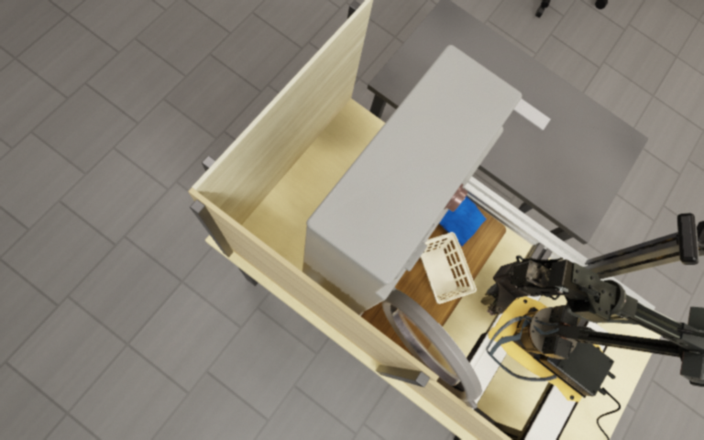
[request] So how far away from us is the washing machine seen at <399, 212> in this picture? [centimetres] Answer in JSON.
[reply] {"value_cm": 66}
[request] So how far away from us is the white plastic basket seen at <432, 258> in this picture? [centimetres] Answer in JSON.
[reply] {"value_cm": 115}
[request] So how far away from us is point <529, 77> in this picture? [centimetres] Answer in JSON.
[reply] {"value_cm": 148}
